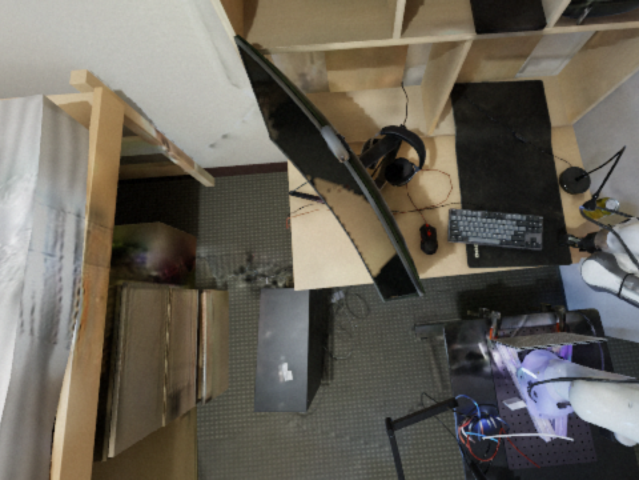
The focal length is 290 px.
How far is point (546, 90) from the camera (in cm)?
125.1
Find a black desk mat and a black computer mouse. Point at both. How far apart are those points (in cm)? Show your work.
Black desk mat: pixel (485, 166), depth ≈ 119.8 cm
Black computer mouse: pixel (429, 236), depth ≈ 111.0 cm
Difference in the image plane ≈ 38.5 cm
Depth difference = 119.8 - 111.0 = 8.8 cm
Total distance = √(difference in the image plane² + depth difference²) = √(38.5² + 8.8²) = 39.5 cm
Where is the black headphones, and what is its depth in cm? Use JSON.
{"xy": [406, 170], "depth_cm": 100.5}
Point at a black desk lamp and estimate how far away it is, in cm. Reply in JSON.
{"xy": [577, 180], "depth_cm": 116.1}
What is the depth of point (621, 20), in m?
0.756
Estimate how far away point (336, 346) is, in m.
1.801
